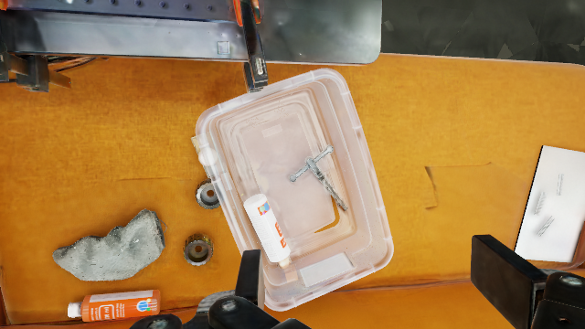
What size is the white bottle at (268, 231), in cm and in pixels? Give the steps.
Actual size ≈ 14.5 cm
Edges: (252, 196), (281, 260)
Apparent size = √((281 - 252)² + (260 - 196)²) = 70 px
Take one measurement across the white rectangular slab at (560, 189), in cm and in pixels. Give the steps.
Actual size ≈ 30.0 cm
Edges: (542, 260), (571, 150)
Apparent size = √((571 - 542)² + (260 - 150)²) = 114 px
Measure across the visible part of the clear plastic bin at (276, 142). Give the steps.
Actual size ≈ 28.1 cm
Edges: (225, 216), (372, 162)
Apparent size = √((372 - 225)² + (216 - 162)²) = 157 px
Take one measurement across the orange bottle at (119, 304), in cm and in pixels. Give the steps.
Actual size ≈ 4.8 cm
Edges: (119, 292), (121, 317)
Apparent size = √((121 - 119)² + (317 - 292)²) = 25 px
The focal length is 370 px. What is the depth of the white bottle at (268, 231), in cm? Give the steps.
Depth = focal length · actual size / apparent size = 370 · 14.5 / 70 = 76.6 cm
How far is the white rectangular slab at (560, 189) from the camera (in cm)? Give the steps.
Depth = focal length · actual size / apparent size = 370 · 30.0 / 114 = 97.4 cm
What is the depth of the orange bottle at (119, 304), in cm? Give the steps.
Depth = focal length · actual size / apparent size = 370 · 4.8 / 25 = 71.0 cm
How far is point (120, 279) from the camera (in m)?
0.727
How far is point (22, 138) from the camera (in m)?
0.668
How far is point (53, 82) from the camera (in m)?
0.521
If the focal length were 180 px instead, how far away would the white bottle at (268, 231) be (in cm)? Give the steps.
Depth = focal length · actual size / apparent size = 180 · 14.5 / 70 = 37.3 cm
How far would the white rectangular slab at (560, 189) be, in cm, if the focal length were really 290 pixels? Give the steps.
Depth = focal length · actual size / apparent size = 290 · 30.0 / 114 = 76.3 cm
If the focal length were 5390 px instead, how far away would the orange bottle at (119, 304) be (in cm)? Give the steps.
Depth = focal length · actual size / apparent size = 5390 · 4.8 / 25 = 1034.9 cm
